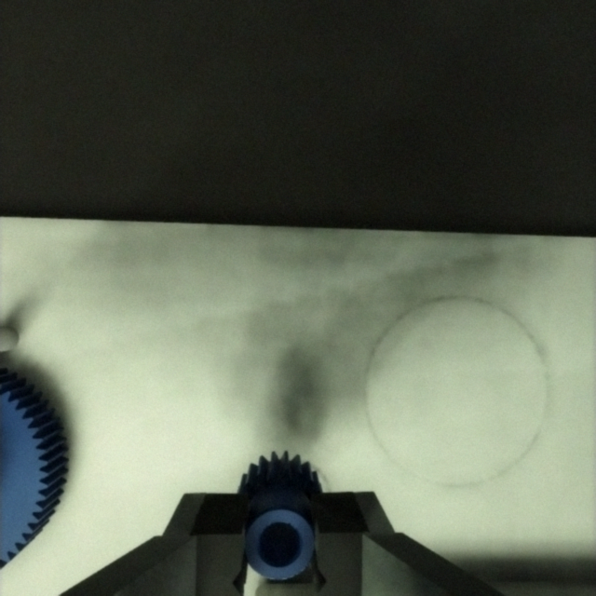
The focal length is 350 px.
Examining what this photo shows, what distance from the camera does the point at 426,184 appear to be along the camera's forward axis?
12.2 cm

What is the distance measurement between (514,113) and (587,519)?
0.456ft

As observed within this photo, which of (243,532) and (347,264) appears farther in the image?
(347,264)

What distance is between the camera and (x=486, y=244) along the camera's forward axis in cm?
11.5

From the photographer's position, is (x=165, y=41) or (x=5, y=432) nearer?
(x=5, y=432)

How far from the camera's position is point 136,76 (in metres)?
0.119

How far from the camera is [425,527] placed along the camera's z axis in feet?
0.365

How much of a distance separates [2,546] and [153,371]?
0.060 meters

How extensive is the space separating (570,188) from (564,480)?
0.325ft

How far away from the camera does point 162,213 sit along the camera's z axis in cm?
11.7

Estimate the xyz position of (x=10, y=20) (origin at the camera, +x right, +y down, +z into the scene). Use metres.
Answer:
(-0.097, -0.093, 0.117)

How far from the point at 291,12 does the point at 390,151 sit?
0.195 ft

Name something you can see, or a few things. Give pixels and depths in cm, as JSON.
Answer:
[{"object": "small blue gear", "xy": [273, 502], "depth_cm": 7.6}]

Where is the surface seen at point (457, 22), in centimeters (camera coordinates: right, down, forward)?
(5.7, -9.8, 12.4)

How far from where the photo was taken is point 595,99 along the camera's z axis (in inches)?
4.94

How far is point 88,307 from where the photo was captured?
0.357 feet

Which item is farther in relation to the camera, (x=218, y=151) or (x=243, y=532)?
(x=218, y=151)

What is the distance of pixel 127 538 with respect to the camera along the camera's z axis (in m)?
0.107
